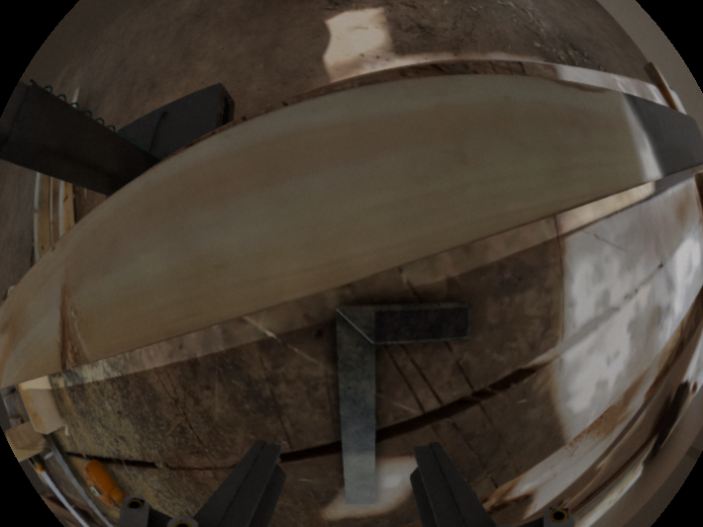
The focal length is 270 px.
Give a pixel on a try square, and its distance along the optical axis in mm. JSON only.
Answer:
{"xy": [433, 320], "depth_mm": 180}

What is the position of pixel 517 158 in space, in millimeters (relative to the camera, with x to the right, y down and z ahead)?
(93, -60, 123)

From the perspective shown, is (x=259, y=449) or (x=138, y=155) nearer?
(x=259, y=449)

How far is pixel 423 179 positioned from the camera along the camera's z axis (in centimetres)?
12.2

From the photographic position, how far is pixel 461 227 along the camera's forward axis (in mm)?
120

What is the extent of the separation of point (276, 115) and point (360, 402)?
0.658 ft

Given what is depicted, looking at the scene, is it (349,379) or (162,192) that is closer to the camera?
(162,192)

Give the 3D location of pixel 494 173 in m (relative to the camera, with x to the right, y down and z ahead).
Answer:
(0.075, -0.048, 0.122)

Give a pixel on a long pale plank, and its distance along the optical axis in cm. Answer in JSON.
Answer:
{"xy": [220, 258], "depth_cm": 11.9}

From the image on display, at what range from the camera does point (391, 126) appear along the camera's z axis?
0.123 meters

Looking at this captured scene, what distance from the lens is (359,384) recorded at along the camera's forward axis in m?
0.186

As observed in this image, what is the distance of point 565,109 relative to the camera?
0.127m

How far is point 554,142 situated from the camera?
0.410 ft

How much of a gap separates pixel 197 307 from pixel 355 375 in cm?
12.2

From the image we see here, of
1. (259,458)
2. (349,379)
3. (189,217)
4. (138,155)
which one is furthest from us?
(138,155)

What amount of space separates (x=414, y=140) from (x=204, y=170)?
0.110 metres

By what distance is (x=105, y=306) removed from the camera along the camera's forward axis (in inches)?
4.59

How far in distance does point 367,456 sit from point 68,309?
10.46 inches

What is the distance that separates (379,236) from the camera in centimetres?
12.0
